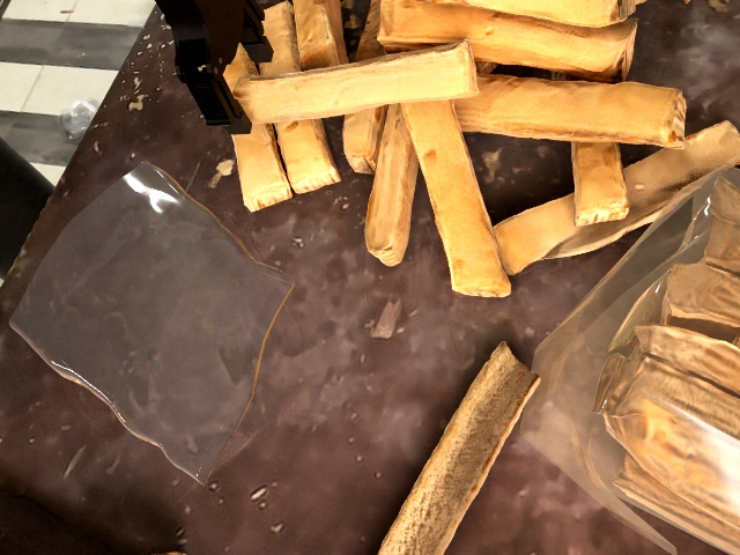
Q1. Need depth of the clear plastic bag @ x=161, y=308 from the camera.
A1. 0.466 m

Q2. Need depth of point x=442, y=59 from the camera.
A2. 0.456 m

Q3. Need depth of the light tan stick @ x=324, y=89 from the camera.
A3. 0.493 m

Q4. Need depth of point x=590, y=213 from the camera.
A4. 0.444 m

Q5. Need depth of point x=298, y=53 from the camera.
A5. 0.576 m

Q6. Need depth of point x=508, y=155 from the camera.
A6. 0.518 m

